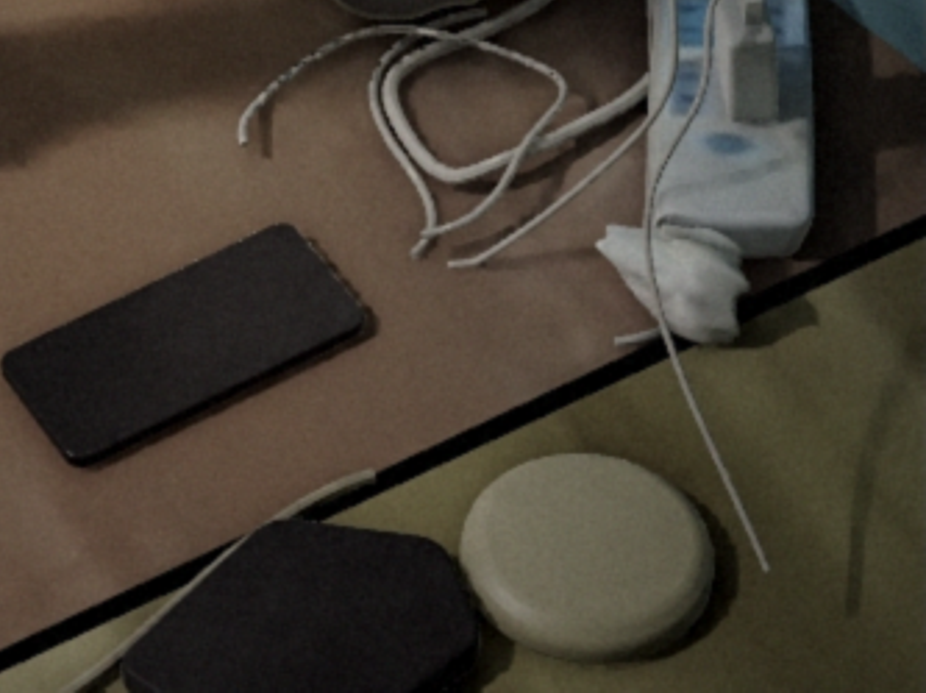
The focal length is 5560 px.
Before I go further, how long is the black phone at <223, 301>?
=> 0.15 m
What distance separates the black phone at <223, 301> from the camera?
=> 2.43 m
